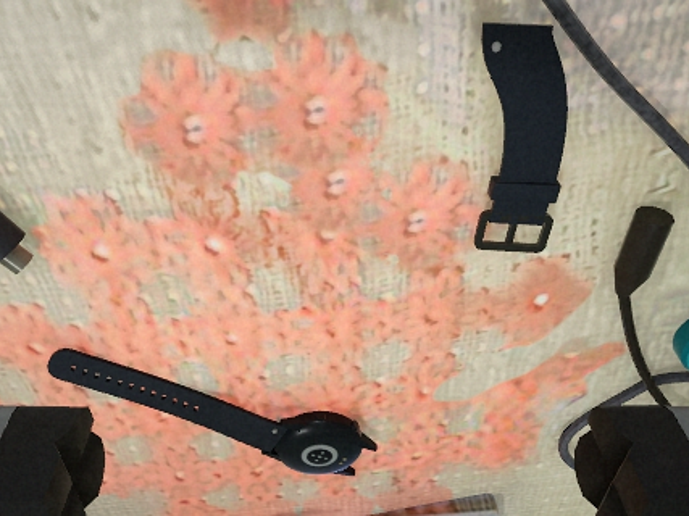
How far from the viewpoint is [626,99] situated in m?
0.206

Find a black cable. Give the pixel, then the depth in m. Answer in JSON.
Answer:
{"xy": [654, 221], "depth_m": 0.230}

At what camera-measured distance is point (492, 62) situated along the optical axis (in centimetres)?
19.7

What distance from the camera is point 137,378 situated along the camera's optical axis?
0.926 feet

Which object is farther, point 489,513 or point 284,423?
point 489,513

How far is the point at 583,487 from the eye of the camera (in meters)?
0.098

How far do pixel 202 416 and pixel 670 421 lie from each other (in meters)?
0.247

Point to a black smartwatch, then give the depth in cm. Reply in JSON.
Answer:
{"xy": [336, 432], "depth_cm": 30.1}

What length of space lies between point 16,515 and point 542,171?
0.641 feet

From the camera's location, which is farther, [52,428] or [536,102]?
[536,102]

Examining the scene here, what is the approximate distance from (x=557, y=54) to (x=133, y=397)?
0.238m

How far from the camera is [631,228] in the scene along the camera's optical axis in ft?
0.775

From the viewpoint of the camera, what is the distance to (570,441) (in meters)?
0.316

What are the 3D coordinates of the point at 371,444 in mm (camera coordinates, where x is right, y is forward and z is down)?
(14, 312, 97)

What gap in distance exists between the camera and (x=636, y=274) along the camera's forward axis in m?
0.242

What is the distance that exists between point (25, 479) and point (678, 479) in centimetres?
8.6

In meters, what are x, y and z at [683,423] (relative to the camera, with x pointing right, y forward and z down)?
(0.049, 0.089, 0.024)

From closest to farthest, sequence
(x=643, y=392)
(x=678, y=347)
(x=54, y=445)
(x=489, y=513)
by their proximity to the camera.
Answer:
(x=54, y=445)
(x=678, y=347)
(x=643, y=392)
(x=489, y=513)

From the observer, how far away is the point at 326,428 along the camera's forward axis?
0.980ft
